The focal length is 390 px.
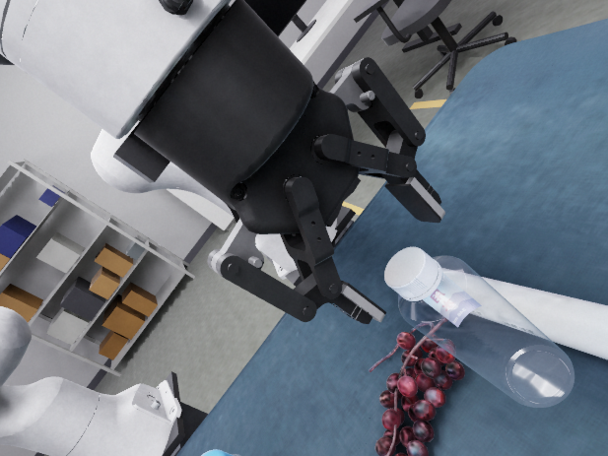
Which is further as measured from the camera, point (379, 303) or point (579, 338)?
point (379, 303)

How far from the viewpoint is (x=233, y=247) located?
0.189m

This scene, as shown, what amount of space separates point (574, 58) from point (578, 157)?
7.42 inches

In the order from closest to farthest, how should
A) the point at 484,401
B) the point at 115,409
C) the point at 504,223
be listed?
the point at 484,401 < the point at 504,223 < the point at 115,409

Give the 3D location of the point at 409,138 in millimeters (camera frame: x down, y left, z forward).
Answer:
(-50, -60, 224)

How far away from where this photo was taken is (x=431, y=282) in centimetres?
23.8

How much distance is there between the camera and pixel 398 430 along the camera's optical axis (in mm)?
367

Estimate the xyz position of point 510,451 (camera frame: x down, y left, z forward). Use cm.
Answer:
(17.8, -16.4, 30.0)

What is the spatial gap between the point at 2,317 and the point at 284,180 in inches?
23.32

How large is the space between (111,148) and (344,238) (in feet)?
1.266

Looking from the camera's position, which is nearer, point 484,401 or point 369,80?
point 369,80

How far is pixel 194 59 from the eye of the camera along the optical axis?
143mm

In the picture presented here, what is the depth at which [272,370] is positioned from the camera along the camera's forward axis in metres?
0.597

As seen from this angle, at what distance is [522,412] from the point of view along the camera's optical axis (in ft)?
1.023

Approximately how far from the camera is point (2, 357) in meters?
0.550

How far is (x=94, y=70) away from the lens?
0.445 feet

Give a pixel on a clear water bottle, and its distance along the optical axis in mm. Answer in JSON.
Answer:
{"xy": [482, 346], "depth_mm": 252}

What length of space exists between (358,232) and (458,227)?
194mm
